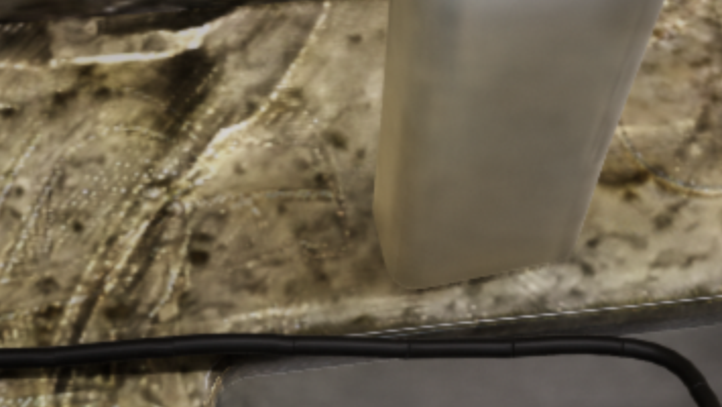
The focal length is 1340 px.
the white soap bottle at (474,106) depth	0.335 m
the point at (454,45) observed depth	0.309 m
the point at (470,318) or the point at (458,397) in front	the point at (470,318)
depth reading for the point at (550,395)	0.504 m
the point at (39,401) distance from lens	0.408 m
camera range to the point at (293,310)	0.425 m
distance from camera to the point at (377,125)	0.459 m
